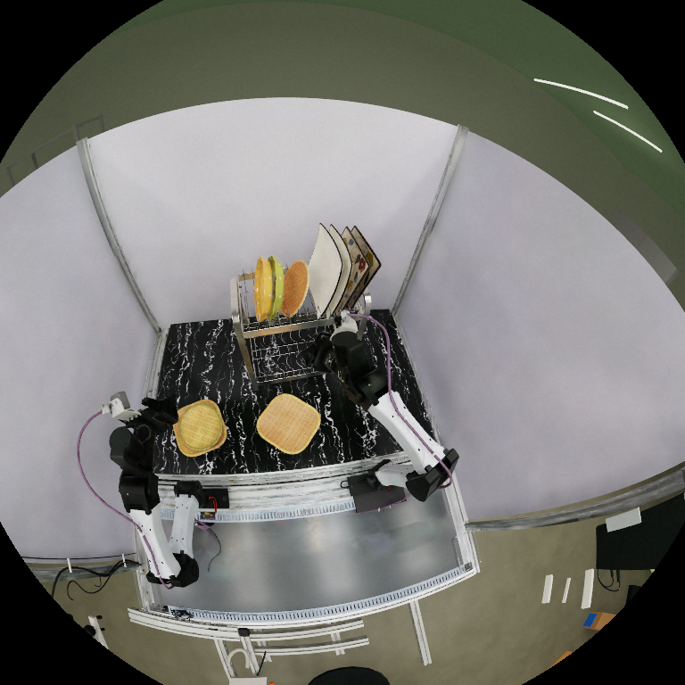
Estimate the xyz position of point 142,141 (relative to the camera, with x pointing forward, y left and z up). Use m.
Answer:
(0.469, 0.598, 0.600)

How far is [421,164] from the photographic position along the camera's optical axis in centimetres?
74.3

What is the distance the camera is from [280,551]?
66.2cm

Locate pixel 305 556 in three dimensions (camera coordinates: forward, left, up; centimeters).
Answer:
(66.4, 12.0, -69.3)

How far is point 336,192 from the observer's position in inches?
31.41

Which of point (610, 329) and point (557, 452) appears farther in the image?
point (557, 452)

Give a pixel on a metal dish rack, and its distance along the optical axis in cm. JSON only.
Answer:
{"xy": [244, 320], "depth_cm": 102.8}

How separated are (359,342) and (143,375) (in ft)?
3.295

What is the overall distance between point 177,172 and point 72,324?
1.850 ft

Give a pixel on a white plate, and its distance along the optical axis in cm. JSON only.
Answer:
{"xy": [329, 260], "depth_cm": 75.2}

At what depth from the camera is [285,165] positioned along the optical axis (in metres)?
0.685

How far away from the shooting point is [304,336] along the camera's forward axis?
117.5 centimetres

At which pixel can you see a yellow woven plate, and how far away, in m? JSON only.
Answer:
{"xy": [198, 418], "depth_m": 0.863}

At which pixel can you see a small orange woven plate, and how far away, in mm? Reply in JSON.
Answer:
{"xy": [297, 278], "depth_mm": 804}

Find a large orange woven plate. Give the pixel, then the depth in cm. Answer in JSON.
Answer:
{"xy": [219, 441], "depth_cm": 82.9}

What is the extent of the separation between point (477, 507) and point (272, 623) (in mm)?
817

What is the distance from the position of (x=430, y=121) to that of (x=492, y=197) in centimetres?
32.4

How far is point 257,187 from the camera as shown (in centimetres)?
72.6

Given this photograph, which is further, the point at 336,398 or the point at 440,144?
the point at 336,398

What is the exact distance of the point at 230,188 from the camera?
70.3 centimetres

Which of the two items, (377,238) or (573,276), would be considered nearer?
(573,276)

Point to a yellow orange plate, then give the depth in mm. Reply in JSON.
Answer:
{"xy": [266, 273], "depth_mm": 673}

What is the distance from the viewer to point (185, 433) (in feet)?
2.694
